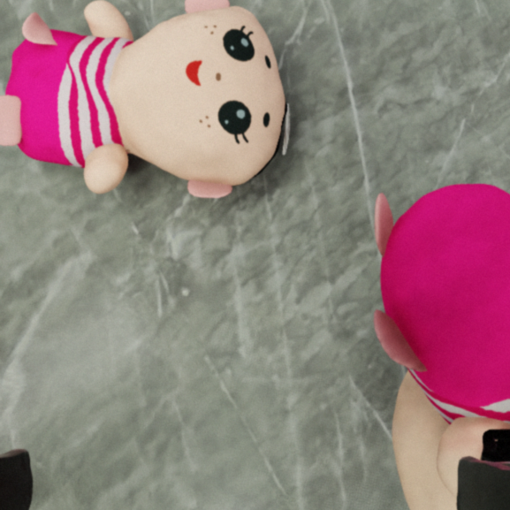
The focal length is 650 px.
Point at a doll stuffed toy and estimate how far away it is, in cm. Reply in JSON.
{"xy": [234, 110], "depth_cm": 38.3}
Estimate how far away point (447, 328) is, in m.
0.202
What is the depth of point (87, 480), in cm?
40.9
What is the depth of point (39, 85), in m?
0.388
